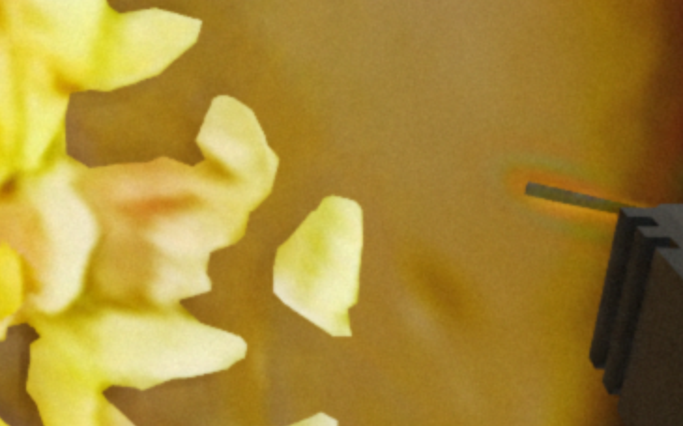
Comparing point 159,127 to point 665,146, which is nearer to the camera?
point 665,146

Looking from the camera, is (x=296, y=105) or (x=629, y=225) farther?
(x=296, y=105)

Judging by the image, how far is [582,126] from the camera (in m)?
0.156

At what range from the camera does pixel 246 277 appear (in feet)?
0.588

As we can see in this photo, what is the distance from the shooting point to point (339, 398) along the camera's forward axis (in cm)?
16.9

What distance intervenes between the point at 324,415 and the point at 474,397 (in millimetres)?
33

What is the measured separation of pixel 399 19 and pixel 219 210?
0.196ft

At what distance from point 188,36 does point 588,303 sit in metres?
0.109

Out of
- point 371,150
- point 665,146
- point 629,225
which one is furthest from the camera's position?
point 371,150

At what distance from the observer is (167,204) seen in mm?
181

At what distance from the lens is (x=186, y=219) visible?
0.179 m

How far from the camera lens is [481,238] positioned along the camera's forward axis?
0.163 metres

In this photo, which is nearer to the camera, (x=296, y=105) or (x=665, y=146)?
(x=665, y=146)

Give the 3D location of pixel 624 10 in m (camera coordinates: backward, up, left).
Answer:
(-0.152, 0.040, -0.056)

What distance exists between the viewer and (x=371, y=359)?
16.8cm

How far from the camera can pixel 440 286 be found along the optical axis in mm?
165

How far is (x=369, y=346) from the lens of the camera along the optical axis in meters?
0.169

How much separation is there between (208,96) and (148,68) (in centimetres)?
1.6

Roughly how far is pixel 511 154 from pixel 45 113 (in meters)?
0.110

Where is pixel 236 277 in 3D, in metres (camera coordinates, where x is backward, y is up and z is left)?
(-0.180, -0.016, 0.025)

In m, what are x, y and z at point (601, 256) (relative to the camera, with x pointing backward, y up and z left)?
(-0.154, -0.009, -0.053)

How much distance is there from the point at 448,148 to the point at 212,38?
63mm

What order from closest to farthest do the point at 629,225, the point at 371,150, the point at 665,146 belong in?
the point at 629,225, the point at 665,146, the point at 371,150
